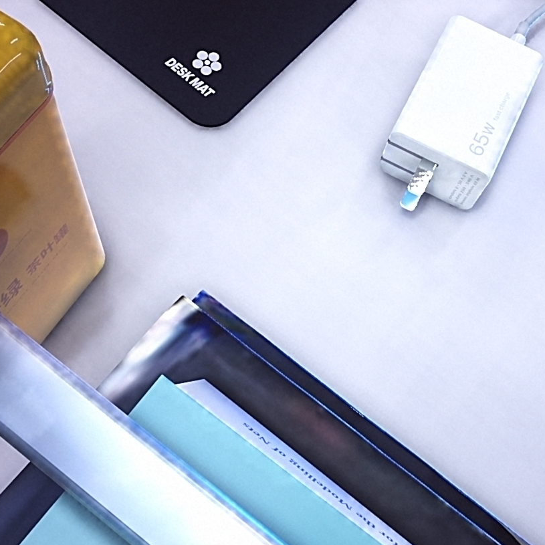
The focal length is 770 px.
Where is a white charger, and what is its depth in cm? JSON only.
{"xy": [439, 122], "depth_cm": 30.4}
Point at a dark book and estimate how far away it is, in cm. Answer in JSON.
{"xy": [387, 493], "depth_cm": 23.9}
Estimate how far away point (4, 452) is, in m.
0.27
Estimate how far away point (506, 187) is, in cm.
33.6
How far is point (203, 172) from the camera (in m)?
0.32
